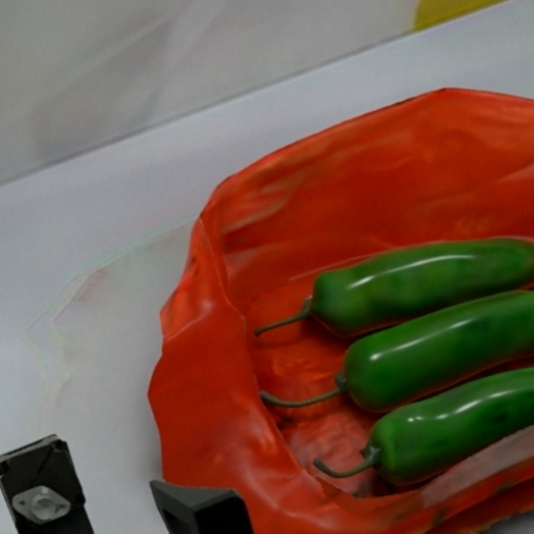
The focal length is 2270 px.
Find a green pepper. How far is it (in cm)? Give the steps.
Position in the image: (443, 345)
Edges: (416, 319), (442, 389)
Apparent size = sqrt((442 - 416)^2 + (389 - 319)^2) = 75 px
Actual size: about 3.8 cm
Distance from the camera = focal length * actual size / apparent size = 2270 * 3.8 / 75 = 115.0 cm
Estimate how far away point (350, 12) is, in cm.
130.6
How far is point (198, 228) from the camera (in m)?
1.124
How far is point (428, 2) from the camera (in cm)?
132.5
